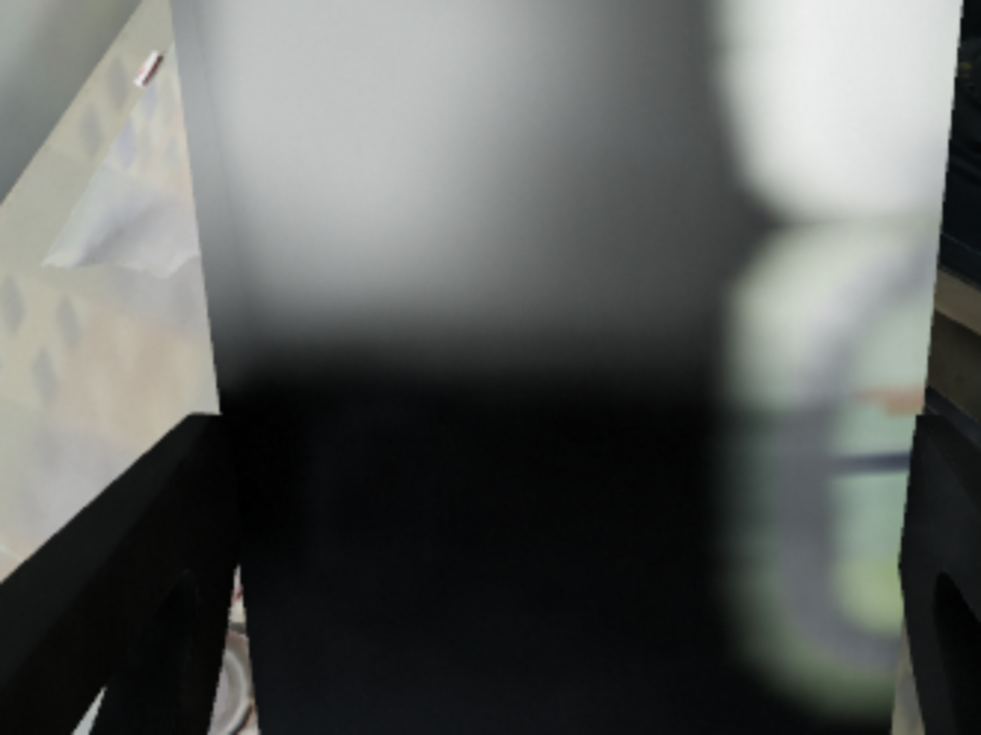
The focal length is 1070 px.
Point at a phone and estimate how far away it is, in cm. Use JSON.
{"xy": [603, 223], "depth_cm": 10.0}
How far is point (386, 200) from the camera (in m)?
0.10
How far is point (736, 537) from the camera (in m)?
0.11
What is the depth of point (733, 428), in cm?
10.6
